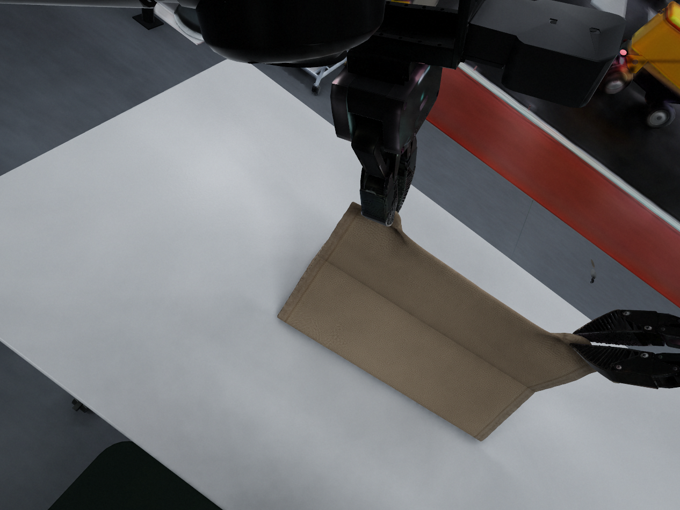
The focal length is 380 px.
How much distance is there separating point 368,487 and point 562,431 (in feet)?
1.138

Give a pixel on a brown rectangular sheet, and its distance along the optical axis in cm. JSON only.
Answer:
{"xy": [448, 347], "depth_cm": 49.5}

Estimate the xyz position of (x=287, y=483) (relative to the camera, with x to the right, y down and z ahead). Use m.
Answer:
(-0.060, 0.262, 0.431)

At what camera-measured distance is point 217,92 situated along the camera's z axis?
682mm

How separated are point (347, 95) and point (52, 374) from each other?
0.417 m

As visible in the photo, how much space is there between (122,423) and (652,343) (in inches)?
21.71

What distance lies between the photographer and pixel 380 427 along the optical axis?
1.639ft

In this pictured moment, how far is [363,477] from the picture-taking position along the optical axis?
18.24 inches

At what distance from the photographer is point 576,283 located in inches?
81.02

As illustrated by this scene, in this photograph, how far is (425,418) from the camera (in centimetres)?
52.7

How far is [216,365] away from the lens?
0.465 meters

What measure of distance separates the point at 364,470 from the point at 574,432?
1.222 feet

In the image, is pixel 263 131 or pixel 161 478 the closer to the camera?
pixel 263 131

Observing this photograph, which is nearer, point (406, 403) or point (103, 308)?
point (103, 308)

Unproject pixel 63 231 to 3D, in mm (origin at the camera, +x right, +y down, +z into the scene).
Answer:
(-348, -29, 476)

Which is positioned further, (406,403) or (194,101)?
(194,101)

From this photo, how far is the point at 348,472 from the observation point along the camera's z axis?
0.460m

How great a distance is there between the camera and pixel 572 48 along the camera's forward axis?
0.186 metres
